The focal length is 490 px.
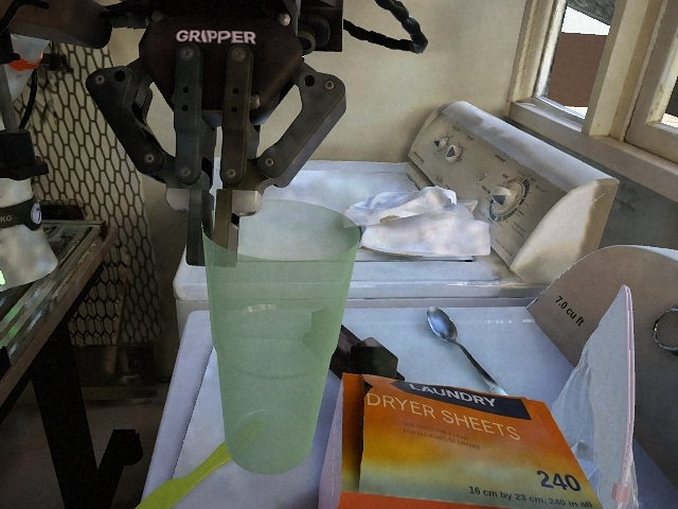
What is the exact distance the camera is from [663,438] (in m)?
0.512

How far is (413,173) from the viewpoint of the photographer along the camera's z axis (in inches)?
52.52

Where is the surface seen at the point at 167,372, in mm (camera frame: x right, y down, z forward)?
(-602, 416, 1739)

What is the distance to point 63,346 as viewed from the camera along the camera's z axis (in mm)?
1011

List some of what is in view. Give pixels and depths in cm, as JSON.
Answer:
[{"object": "tumbler", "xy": [264, 327], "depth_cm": 22.9}, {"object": "white cloth", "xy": [385, 213], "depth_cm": 90.0}, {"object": "metal spoon", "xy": [442, 330], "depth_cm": 68.9}, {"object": "yellow green utensil", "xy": [166, 498], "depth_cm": 42.8}]

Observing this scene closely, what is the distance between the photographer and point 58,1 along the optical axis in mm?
316

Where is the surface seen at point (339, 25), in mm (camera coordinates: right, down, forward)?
(0, -153, 330)

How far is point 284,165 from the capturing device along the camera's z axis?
23.7 cm

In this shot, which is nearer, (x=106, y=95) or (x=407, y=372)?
(x=106, y=95)

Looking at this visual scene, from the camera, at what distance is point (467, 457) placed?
32.8cm

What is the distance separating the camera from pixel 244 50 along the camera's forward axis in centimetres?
23.7

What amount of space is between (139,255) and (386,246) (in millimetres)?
875

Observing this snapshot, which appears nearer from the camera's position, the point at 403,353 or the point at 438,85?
the point at 403,353

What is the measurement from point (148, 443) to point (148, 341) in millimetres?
331

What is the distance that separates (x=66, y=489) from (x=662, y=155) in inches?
56.56

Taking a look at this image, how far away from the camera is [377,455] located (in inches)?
12.44

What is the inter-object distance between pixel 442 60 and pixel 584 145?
47.4 centimetres
